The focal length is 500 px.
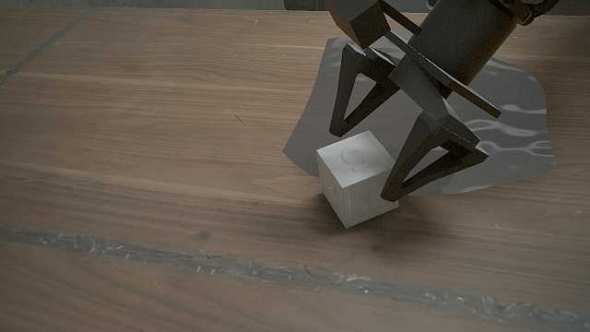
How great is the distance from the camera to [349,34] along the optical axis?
33.1 centimetres

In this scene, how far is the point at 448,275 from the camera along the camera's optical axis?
375mm

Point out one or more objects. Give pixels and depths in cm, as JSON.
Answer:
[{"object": "white block", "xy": [340, 162], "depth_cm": 40.6}]

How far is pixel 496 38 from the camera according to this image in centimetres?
34.9

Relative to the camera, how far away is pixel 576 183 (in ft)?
1.407

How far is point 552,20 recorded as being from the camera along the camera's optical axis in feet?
2.115

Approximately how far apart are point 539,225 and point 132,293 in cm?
33.1

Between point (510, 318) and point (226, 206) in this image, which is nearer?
point (510, 318)

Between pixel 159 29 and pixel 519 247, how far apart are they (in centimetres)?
60.6

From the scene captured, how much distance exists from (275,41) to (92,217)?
353mm

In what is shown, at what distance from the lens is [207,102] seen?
1.945 ft

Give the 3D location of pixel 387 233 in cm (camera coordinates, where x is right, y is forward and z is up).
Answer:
(7.7, 41.2, -5.6)

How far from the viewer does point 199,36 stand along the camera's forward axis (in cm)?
73.0

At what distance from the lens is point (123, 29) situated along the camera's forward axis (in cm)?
77.8

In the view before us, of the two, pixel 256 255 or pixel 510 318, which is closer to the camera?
pixel 510 318

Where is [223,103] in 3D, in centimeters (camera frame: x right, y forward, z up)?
(-8.5, 58.7, 7.4)

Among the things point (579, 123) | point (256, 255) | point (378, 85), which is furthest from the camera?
point (579, 123)

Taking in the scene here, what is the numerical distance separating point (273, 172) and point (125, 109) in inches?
9.12
